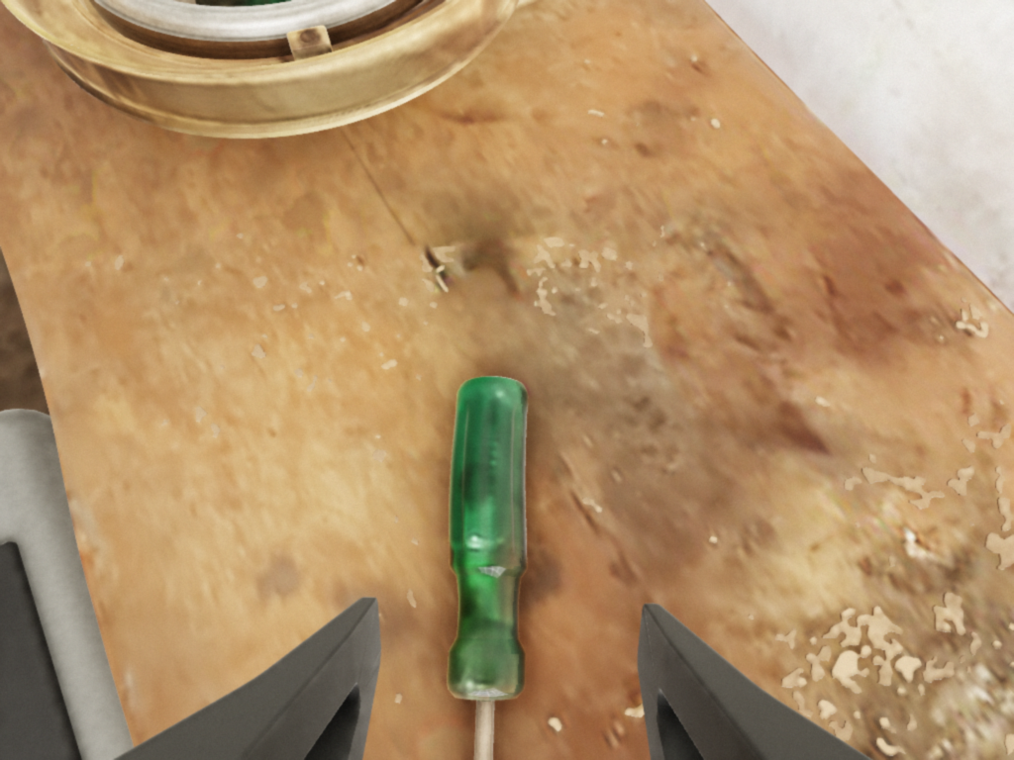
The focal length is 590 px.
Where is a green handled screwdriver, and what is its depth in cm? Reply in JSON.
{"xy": [492, 636], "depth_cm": 16.8}
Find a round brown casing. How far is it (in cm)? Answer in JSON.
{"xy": [96, 51], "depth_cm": 21.3}
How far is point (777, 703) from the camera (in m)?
0.07
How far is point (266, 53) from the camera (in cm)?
21.1
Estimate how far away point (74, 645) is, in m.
0.45
